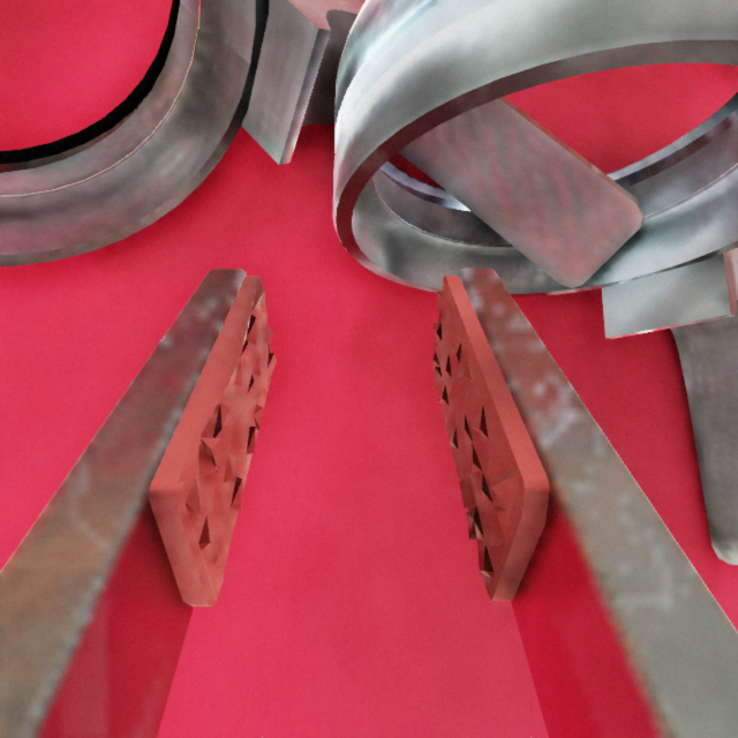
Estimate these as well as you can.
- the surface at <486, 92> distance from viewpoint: 4.7 cm
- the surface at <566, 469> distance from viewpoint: 3.6 cm
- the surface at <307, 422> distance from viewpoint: 10.0 cm
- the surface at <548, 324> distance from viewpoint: 11.5 cm
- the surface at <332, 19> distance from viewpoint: 8.2 cm
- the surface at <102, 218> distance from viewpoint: 8.7 cm
